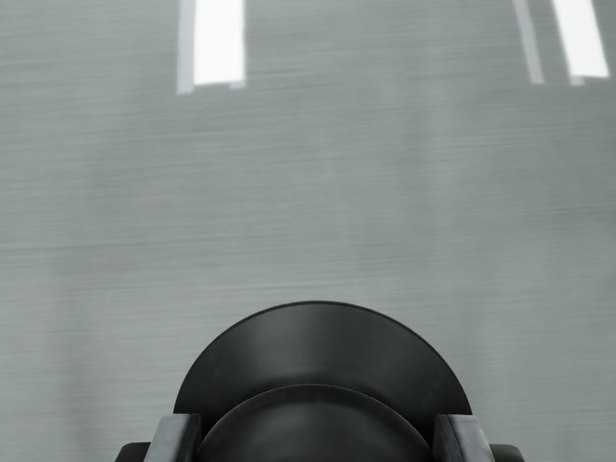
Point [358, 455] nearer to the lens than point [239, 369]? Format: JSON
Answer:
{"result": true}
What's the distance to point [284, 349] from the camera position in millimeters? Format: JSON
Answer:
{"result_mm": 153}
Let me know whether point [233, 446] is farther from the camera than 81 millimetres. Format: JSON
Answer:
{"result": true}
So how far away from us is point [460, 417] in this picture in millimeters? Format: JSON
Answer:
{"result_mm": 147}
